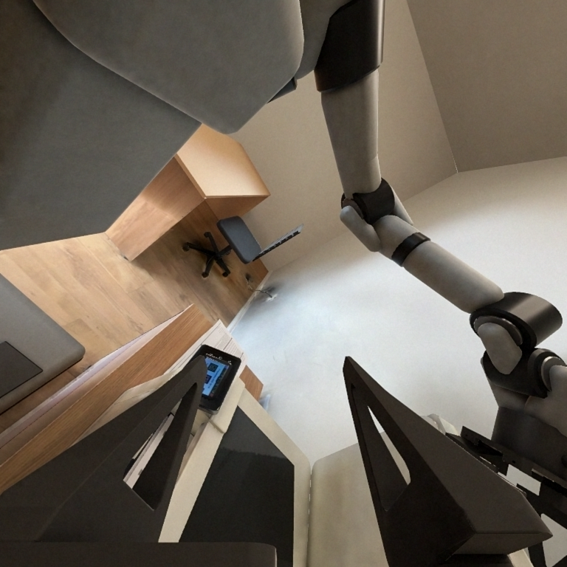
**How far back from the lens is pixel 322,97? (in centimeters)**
Pixel 322,97 has a depth from the camera of 27.5cm.

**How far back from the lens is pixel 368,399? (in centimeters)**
Pixel 368,399 has a depth from the camera of 8.9cm.

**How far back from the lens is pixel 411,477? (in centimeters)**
Pixel 411,477 has a depth from the camera of 6.1cm.

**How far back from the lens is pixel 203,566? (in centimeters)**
Pixel 203,566 has a depth from the camera of 3.8cm.

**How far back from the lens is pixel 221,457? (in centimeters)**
Pixel 221,457 has a depth from the camera of 27.2cm.

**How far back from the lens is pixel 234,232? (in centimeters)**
Pixel 234,232 has a depth from the camera of 171.0cm.

